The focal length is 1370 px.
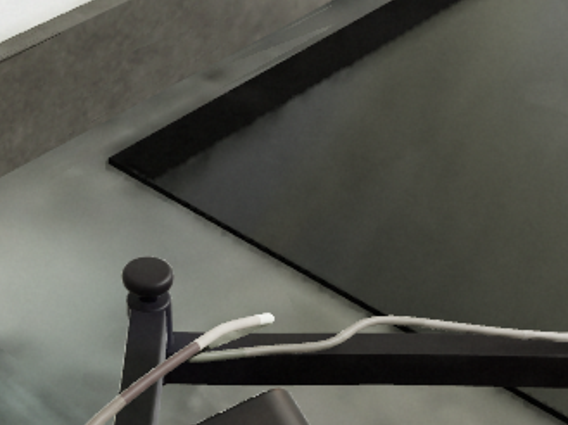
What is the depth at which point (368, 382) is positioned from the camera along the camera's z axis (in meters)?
0.68

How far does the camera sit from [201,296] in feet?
3.08

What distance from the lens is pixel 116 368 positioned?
878mm

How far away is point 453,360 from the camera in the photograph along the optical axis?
2.198 feet

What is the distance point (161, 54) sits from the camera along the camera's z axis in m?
1.13

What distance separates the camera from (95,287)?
94.3 centimetres

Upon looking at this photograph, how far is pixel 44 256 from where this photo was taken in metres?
0.97

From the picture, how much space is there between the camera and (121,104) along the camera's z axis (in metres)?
1.12

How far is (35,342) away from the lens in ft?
2.94
